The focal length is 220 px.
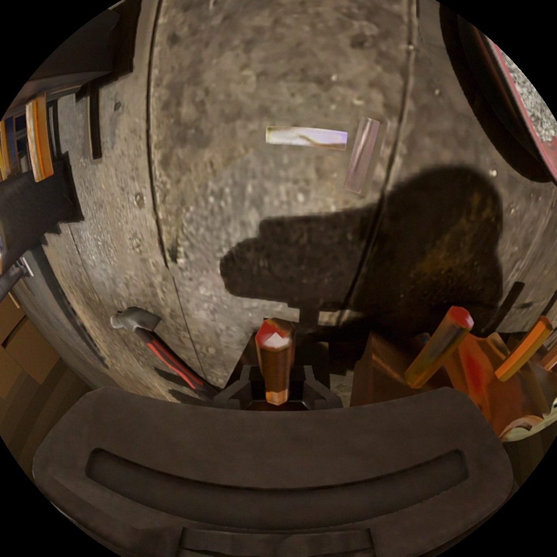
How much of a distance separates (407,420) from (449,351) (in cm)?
7.0

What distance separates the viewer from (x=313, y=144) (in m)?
0.116

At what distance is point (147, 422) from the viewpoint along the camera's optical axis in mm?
67

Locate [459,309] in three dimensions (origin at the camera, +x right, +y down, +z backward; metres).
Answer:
(0.116, 0.020, -0.106)

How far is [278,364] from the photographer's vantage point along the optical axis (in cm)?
10.3

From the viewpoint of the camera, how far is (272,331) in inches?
4.13

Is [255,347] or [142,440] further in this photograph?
[255,347]

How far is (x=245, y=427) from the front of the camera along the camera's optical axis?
0.073 m

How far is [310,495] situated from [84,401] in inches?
4.15

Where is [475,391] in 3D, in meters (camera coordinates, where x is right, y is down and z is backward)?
(0.182, 0.105, -0.126)

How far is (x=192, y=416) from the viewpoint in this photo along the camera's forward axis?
7.5cm

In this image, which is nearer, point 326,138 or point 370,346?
point 326,138

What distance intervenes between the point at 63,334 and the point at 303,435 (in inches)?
32.09

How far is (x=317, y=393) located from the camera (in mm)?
104

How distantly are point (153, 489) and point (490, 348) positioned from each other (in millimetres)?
298

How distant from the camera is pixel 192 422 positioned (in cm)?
7.2

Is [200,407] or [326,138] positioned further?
[326,138]
